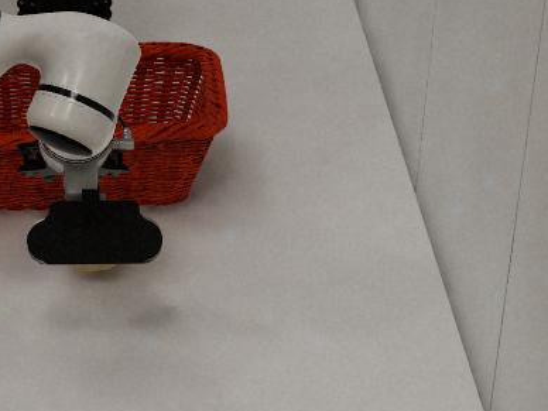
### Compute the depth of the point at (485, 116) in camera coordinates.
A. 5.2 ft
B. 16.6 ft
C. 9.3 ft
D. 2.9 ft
A

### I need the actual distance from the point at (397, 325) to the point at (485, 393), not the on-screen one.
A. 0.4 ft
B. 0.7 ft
A

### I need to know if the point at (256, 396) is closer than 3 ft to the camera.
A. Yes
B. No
B

